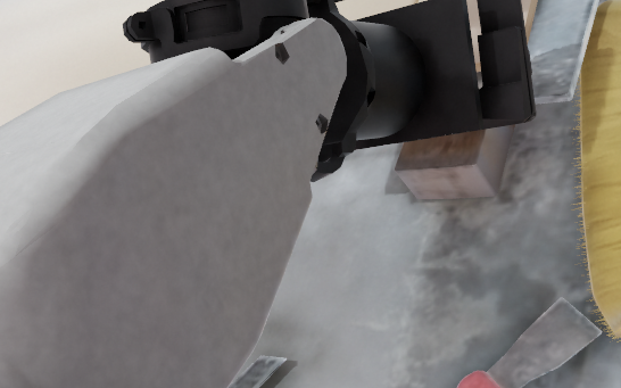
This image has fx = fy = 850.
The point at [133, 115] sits 233 millimeters from the camera.
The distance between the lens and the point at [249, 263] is 264 millimeters.
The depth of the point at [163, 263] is 235 millimeters.
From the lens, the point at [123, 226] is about 225 millimeters away.
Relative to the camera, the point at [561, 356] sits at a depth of 420 millimeters.
